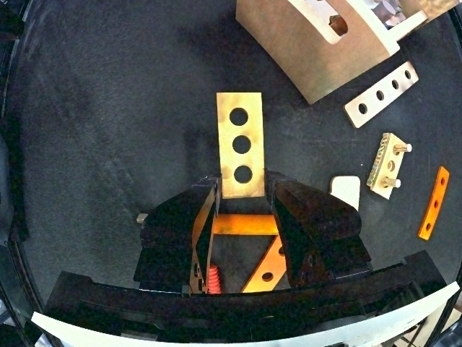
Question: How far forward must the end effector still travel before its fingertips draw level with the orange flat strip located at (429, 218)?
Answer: 0.011 m

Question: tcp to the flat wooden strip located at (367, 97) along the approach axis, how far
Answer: 0.087 m

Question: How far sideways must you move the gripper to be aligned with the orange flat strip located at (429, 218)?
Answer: Right by 0.282 m

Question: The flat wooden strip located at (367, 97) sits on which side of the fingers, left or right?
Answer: Right

